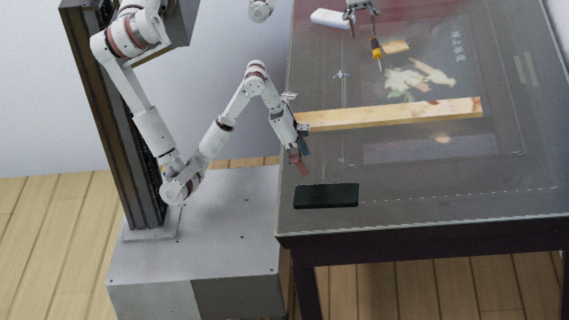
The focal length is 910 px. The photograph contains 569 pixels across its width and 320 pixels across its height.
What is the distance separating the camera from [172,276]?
289.5 cm

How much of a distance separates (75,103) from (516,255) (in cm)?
191.0

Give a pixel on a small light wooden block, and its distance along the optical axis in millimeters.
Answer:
(385, 47), 2964 millimeters

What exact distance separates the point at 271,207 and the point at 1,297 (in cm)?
119.1

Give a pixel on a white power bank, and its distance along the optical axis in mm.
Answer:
(332, 17), 3126 mm

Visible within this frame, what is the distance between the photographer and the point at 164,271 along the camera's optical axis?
291.6 cm

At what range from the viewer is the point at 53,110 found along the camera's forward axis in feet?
12.758

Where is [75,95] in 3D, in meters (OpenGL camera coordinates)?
(-0.883, 0.272, -3.835)

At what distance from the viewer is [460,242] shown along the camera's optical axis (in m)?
2.353

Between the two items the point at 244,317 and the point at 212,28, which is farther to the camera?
the point at 212,28

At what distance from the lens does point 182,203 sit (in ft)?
10.426

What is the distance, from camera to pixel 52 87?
12.516 ft

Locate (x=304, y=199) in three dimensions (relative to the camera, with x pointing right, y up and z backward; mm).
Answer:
(53, -105, -2402)

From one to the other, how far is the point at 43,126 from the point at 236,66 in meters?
0.914

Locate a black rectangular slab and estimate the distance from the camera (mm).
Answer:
(326, 193), 2410 mm

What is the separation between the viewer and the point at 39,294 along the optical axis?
3496mm

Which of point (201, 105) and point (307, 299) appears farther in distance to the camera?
point (201, 105)

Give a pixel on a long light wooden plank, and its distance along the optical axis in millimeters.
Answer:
(380, 112), 2663 millimeters

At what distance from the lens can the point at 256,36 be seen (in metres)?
3.614

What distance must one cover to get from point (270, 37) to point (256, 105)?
33.4 centimetres

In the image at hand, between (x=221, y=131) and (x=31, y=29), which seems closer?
(x=221, y=131)
